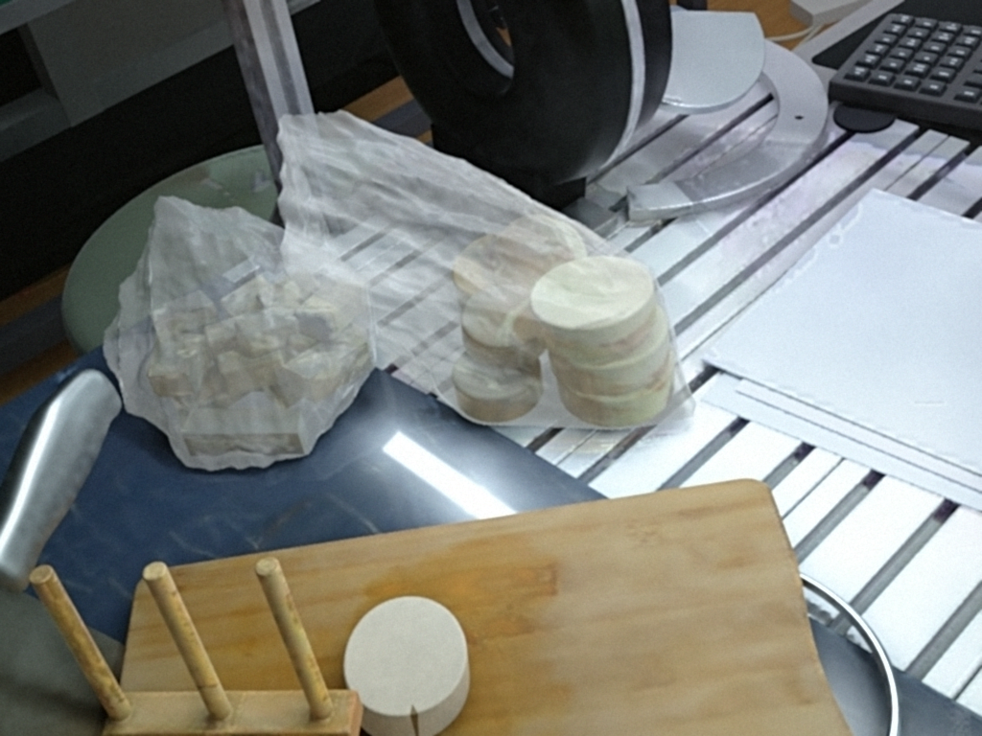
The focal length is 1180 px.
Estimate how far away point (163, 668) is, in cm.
57.9
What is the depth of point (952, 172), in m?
0.828
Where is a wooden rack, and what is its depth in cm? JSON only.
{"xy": [151, 707], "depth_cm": 49.1}
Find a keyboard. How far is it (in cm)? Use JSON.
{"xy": [891, 57], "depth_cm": 91.2}
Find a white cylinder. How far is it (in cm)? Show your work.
Location: (430, 685)
Endpoints: (344, 666), (468, 666)
Size in the image = 468 - 344 = 124 px
Real size: about 5.7 cm
Depth = focal length * real size / size in the image = 1180 * 5.7 / 124 = 54.2 cm
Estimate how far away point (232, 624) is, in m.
0.593
